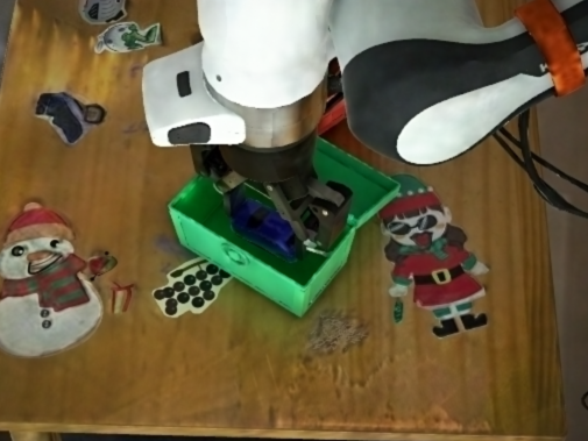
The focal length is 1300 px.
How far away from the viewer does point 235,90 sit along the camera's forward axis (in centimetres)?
87.3

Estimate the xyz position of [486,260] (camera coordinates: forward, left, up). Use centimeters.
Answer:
(111.7, -16.5, -3.4)

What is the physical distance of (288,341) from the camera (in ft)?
3.518

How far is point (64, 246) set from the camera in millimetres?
1120

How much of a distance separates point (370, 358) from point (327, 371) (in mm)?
37

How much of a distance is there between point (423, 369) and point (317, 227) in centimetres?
14.8

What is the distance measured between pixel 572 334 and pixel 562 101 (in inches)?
19.26

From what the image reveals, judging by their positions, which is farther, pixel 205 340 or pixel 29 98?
pixel 29 98

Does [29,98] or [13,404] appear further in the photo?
[29,98]

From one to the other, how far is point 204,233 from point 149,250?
2.79 inches

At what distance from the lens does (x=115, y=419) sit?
1.033 meters

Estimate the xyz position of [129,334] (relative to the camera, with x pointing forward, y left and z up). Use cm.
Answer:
(107.4, 13.6, -9.4)

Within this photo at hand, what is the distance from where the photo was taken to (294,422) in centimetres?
103.3

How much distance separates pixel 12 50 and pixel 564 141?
134.9 cm

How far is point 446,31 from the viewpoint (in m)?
0.787

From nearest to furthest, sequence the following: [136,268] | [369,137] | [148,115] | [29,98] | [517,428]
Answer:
[369,137], [148,115], [517,428], [136,268], [29,98]

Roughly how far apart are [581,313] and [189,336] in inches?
48.23

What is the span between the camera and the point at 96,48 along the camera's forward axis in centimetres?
124.1

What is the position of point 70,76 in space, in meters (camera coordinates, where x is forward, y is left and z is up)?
(1.223, 0.210, 0.136)

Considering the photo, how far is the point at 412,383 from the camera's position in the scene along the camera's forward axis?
105.3 cm

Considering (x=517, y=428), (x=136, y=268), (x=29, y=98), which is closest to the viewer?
(x=517, y=428)

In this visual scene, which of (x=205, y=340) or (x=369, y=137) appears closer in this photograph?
(x=369, y=137)

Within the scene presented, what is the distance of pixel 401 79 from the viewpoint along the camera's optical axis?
775mm
